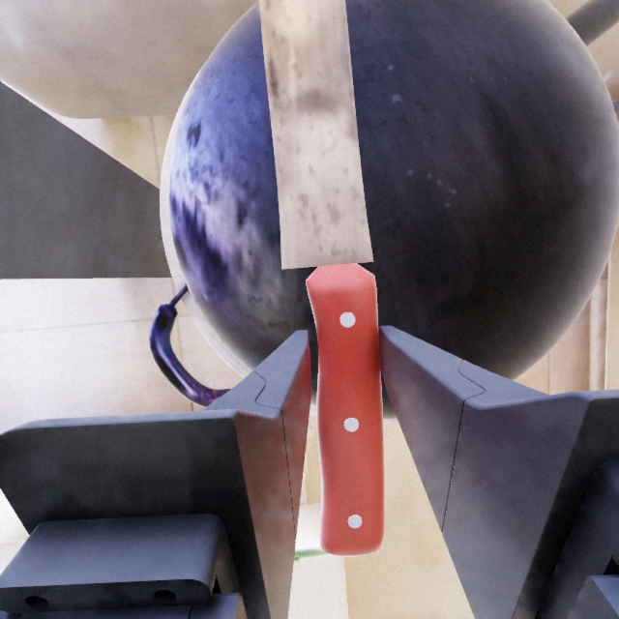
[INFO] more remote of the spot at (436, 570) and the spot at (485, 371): The spot at (436, 570)
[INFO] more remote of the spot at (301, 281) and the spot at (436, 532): The spot at (436, 532)
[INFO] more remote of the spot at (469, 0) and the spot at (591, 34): The spot at (591, 34)
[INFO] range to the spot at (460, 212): 168 millimetres
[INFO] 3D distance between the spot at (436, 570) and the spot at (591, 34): 983 millimetres
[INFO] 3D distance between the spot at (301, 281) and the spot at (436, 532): 841 millimetres
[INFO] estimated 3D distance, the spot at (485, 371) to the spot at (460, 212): 126 millimetres
